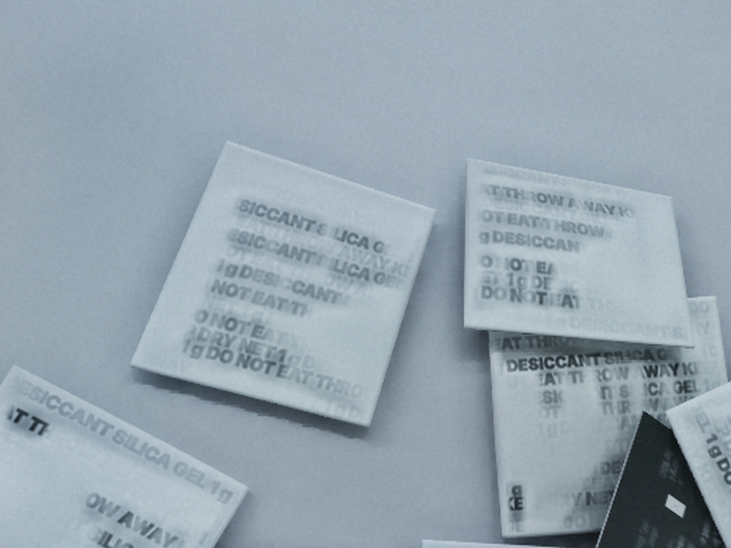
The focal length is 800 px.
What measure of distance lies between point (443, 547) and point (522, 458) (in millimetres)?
19

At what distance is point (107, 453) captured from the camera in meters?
0.124

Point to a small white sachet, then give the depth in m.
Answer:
(35, 495), 0.119 m

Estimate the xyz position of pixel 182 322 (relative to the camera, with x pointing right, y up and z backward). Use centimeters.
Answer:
(-2.9, -0.8, -12.8)

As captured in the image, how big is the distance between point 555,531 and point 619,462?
15 millimetres

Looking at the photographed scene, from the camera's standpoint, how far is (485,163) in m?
0.142

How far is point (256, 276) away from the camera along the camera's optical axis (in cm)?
13.0

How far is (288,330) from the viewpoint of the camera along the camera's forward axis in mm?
130

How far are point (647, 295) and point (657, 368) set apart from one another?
13mm

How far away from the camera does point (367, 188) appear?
137mm

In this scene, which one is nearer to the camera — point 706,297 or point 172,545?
point 172,545

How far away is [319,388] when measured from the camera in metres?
0.130

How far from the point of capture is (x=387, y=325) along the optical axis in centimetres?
13.2

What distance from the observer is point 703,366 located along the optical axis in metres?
0.138

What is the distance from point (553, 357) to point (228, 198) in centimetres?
6.1

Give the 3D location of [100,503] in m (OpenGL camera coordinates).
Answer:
(-0.039, -0.034, -0.121)
